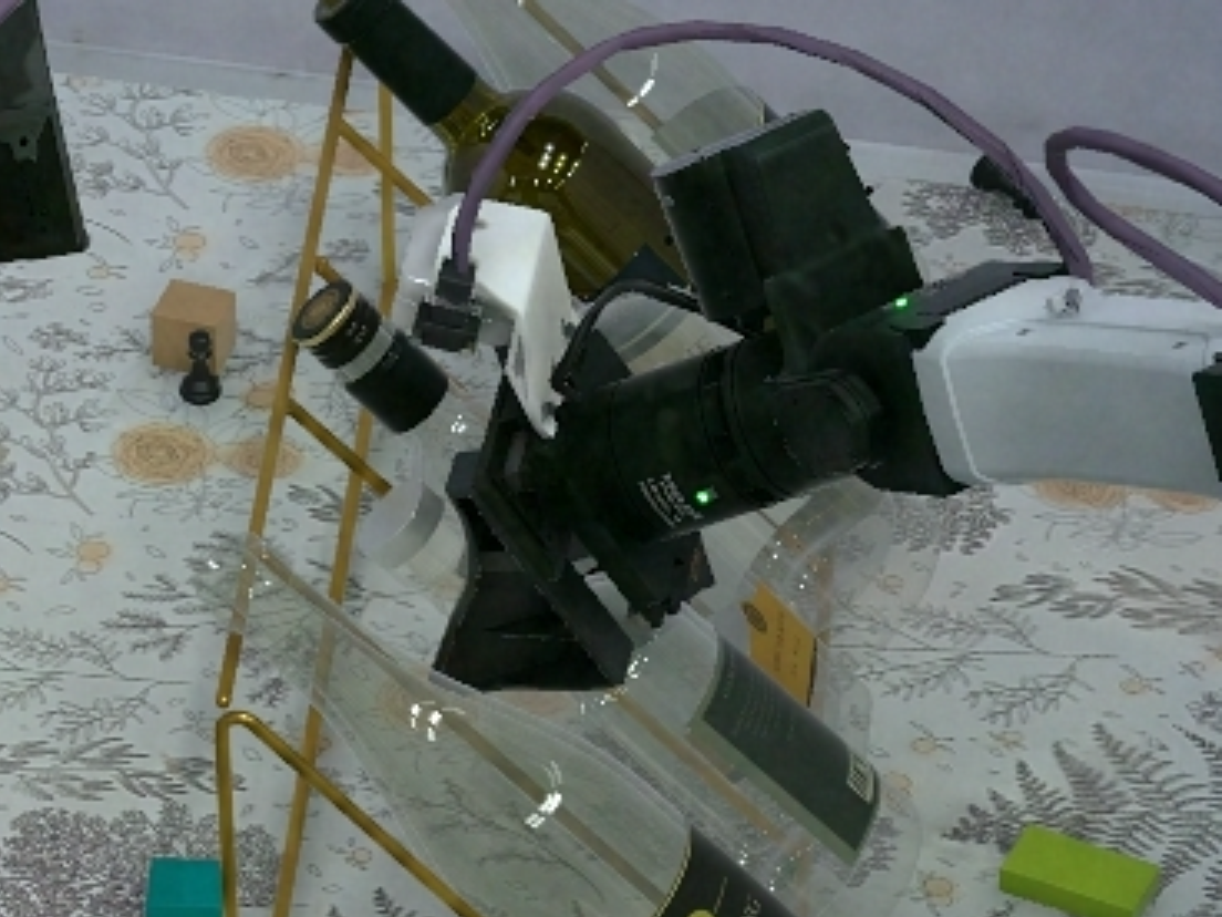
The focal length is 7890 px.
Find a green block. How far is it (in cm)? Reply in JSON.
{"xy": [1130, 888], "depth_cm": 288.6}
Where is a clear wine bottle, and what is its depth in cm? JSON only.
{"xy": [586, 898], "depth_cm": 270.8}
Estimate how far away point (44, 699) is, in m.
2.996
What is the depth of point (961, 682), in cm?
299.7
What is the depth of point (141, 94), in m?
3.299
